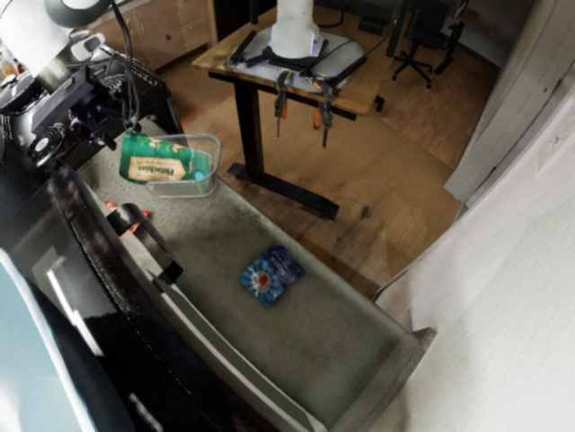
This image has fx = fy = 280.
Checking the surface at 380,214 against the clear plastic lunchbox at pixel 207,143, the farther from the camera turns out to be the surface at 380,214.
The distance from the camera to the blue packet at pixel 273,264 is 0.49 m.
Looking at the surface at 268,130 and the surface at 117,79, the camera sits closer to the surface at 117,79.
